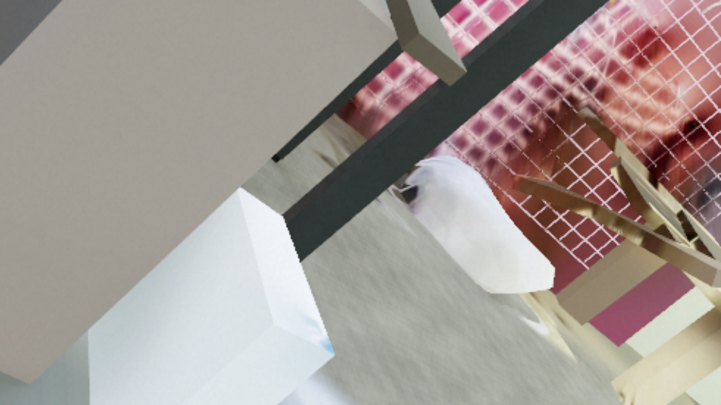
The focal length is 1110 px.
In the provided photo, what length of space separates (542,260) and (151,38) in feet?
5.113

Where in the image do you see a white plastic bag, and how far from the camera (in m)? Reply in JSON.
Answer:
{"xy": [445, 207], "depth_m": 2.073}

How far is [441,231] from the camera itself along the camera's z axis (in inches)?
80.98

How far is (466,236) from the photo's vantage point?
205.7 cm

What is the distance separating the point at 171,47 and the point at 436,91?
465 millimetres

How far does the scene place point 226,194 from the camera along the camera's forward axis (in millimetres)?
759

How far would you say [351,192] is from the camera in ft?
3.750

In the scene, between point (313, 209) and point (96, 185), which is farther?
point (313, 209)

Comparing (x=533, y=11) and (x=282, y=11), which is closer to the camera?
(x=282, y=11)

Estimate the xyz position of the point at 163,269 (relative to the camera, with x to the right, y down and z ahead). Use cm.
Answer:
(-15.7, 5.3, 89.2)

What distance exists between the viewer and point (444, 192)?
6.863 feet

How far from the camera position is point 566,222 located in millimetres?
2435

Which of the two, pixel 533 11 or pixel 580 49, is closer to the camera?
pixel 533 11

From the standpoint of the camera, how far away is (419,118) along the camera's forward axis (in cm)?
110.9

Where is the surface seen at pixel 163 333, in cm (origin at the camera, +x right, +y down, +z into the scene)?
(-14.7, 9.8, 83.5)

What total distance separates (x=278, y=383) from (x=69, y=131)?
0.751 ft

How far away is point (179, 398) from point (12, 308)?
0.425 feet

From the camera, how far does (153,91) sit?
69.5 centimetres
